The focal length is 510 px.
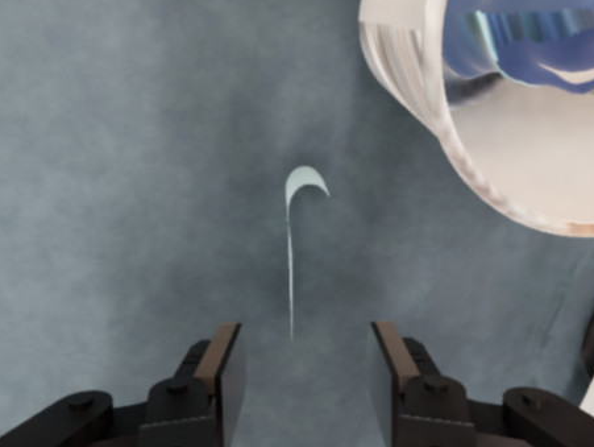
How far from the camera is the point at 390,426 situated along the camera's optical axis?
11.9 cm

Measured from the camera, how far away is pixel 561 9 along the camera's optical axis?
3.16 inches

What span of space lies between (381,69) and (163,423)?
0.101 metres

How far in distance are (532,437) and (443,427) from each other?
22 millimetres

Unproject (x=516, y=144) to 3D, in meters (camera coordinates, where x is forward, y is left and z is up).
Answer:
(0.135, -0.059, 0.021)

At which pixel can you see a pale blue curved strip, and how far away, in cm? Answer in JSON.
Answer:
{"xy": [298, 179], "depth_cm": 16.1}

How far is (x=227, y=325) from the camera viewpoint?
0.148 m

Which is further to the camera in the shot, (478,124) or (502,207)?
(478,124)

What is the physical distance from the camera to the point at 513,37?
9.5cm

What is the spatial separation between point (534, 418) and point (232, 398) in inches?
2.76

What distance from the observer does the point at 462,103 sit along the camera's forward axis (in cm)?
16.4

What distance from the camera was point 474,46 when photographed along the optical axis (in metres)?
0.113

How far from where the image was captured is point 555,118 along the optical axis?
0.452ft

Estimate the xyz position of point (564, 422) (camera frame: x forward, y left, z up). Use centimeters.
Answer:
(9.5, -4.9, -3.6)

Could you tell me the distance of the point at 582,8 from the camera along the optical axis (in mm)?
76

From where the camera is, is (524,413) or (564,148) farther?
(564,148)

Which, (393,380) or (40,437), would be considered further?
(393,380)
